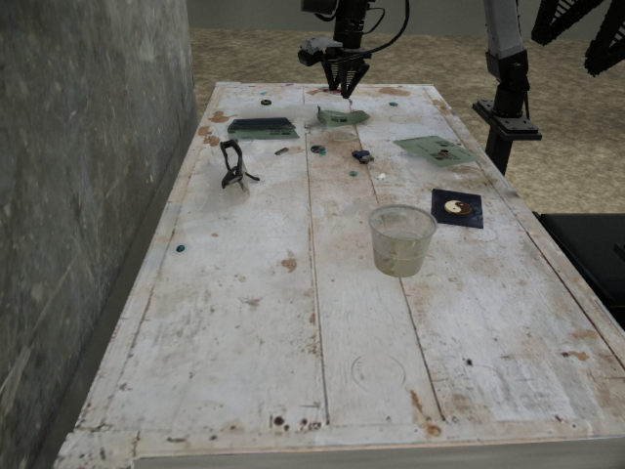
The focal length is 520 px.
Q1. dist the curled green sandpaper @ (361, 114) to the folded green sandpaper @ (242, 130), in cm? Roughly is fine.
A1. About 27 centimeters apart.

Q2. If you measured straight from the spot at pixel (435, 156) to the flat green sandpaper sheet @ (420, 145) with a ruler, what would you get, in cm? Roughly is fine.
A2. It comes to 6 centimeters.

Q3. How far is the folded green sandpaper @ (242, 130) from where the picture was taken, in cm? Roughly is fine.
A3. 109 centimeters.

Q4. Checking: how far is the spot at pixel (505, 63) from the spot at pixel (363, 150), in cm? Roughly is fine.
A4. Straight line: 37 centimeters.

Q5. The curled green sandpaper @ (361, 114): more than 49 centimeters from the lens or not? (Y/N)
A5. Y

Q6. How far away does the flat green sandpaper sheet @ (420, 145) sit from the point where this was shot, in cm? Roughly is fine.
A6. Its depth is about 105 centimeters.

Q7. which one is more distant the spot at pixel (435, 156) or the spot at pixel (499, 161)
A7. It would be the spot at pixel (499, 161).

